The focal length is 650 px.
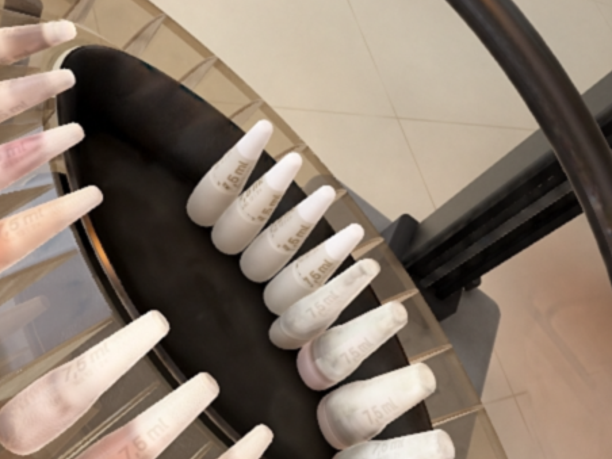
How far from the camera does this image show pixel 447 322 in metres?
1.177

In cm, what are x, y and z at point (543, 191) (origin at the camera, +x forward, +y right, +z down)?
(87.3, 32.2, -5.1)

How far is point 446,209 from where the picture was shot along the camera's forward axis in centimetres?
104.7

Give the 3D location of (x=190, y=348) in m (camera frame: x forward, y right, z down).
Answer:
(0.345, -0.061, 0.063)

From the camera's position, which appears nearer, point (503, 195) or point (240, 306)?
point (240, 306)

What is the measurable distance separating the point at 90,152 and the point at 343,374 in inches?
7.46

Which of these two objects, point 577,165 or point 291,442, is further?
point 291,442

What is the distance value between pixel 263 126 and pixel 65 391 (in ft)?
0.497

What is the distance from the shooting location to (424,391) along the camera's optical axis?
0.975 ft

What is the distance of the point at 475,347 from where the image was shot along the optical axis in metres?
1.183

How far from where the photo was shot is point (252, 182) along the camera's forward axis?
389 mm

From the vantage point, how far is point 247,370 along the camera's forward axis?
355 millimetres

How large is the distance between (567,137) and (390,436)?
22.2cm

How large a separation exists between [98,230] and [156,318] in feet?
0.334

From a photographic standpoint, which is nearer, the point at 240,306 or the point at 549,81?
the point at 549,81

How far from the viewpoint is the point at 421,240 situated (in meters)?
1.051

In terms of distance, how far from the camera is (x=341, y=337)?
33.6 cm
